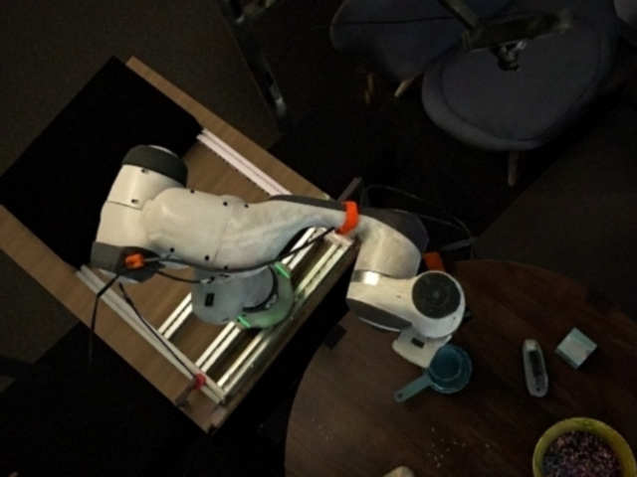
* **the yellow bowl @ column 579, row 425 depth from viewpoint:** 1.40 m.
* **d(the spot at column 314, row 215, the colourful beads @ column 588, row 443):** 0.68 m.
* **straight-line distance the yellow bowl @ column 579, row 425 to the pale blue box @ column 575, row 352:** 0.13 m.
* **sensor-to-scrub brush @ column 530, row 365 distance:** 1.46 m.
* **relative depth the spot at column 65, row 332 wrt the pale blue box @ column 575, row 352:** 1.43 m.
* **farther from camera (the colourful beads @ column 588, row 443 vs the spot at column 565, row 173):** The spot at column 565, row 173.
